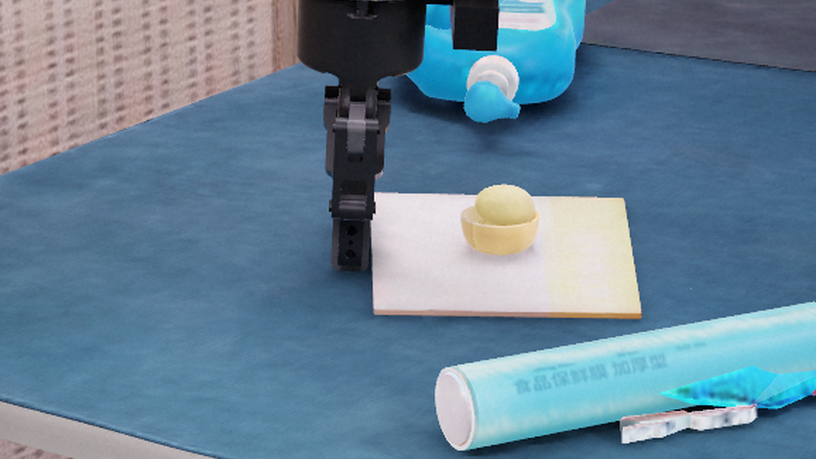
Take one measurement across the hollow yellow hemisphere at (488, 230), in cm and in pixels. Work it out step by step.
Actual size ≈ 4.4 cm
Edges: (461, 228), (536, 235)
Size in pixels = √((536 - 461)² + (235 - 228)²) = 75 px
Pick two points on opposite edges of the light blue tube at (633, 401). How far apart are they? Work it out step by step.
Actual size ≈ 5.5 cm
Edges: (622, 336), (640, 440)
Size in pixels = √((640 - 622)² + (440 - 336)²) = 106 px
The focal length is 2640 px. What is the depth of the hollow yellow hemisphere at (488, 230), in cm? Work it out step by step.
Distance from the camera = focal length · actual size / size in pixels = 2640 · 4.4 / 75 = 154.9 cm
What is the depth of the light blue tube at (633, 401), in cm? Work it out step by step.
Distance from the camera = focal length · actual size / size in pixels = 2640 · 5.5 / 106 = 137.0 cm
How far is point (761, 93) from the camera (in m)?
1.926
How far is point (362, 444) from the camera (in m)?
1.317
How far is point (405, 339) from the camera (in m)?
1.454
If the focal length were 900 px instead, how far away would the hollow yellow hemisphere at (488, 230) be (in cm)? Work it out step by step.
Distance from the camera = focal length · actual size / size in pixels = 900 · 4.4 / 75 = 52.8 cm
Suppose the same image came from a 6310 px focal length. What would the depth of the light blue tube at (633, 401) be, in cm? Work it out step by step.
Distance from the camera = focal length · actual size / size in pixels = 6310 · 5.5 / 106 = 327.4 cm
